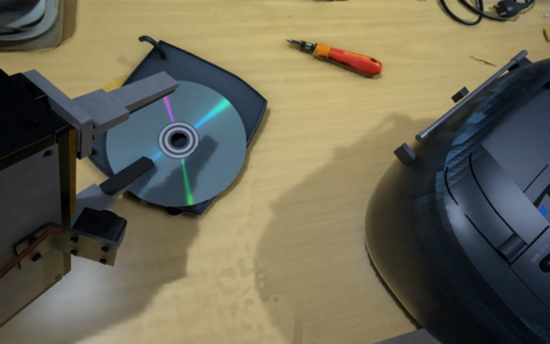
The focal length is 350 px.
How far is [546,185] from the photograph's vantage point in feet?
0.814

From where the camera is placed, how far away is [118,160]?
293 mm

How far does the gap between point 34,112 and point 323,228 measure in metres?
0.243

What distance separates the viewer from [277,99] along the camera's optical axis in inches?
14.25

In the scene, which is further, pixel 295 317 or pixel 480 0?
pixel 480 0

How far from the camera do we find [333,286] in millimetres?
303

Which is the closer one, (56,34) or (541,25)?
(56,34)

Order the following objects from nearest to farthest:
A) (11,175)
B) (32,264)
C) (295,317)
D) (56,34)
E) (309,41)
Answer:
(11,175), (32,264), (295,317), (56,34), (309,41)

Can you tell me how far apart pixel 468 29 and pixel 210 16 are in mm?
348

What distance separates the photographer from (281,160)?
1.106 ft

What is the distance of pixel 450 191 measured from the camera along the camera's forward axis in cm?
21.3

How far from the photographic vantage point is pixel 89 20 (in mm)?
348

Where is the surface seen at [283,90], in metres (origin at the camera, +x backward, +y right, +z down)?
(-0.368, 0.009, -0.086)

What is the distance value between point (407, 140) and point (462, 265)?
19.9 cm

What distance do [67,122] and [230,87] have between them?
0.199 metres

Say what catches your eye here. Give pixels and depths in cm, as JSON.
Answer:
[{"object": "black power cord", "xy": [480, 15], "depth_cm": 48.0}, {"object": "orange bit screwdriver", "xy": [356, 59], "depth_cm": 38.4}]

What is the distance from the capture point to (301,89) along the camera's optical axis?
0.374 metres

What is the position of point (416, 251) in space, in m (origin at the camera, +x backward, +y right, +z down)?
(-0.224, 0.092, 0.052)
